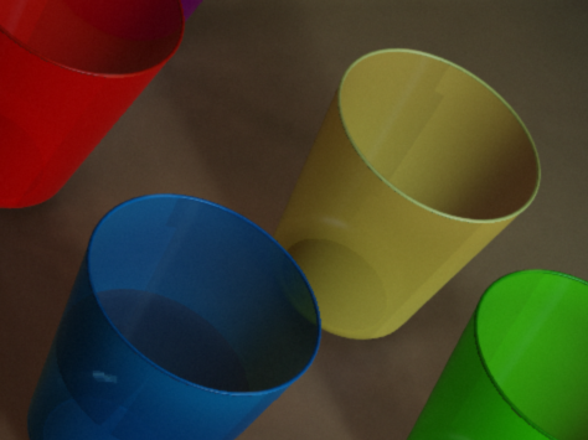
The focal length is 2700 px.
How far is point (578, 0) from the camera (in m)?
1.151
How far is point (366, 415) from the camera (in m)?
0.942
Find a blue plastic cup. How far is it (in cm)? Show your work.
Pixel: (201, 275)
Edge pixels: (60, 320), (276, 399)
Size in the image = √((276 − 60)² + (399 − 320)²) = 230 px
Real size ≈ 7.0 cm
Depth = focal length × real size ÷ size in the image = 2700 × 7.0 ÷ 230 = 82.2 cm
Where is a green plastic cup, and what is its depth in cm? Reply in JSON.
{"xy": [524, 400], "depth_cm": 93.8}
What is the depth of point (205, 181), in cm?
97.6
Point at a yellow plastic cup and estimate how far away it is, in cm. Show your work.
Pixel: (436, 155)
Edge pixels: (323, 119), (462, 266)
Size in the image = √((462 − 323)² + (266 − 119)²) = 202 px
Real size ≈ 6.9 cm
Depth = focal length × real size ÷ size in the image = 2700 × 6.9 ÷ 202 = 92.2 cm
